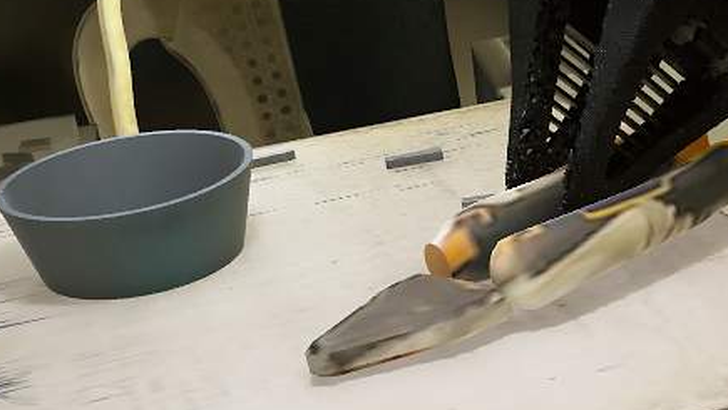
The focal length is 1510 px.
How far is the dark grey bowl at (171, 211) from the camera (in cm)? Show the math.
Actual size ≈ 8.0 cm
Opposite edges: (17, 239), (249, 192)
Size in the image = sqrt((249 - 17)^2 + (239 - 192)^2) = 237 px
Distance from the camera = focal length * actual size / size in the image = 1510 * 8.0 / 237 = 51.0 cm
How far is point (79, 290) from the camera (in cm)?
51.6
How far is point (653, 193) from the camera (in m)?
0.48
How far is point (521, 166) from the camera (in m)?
0.51
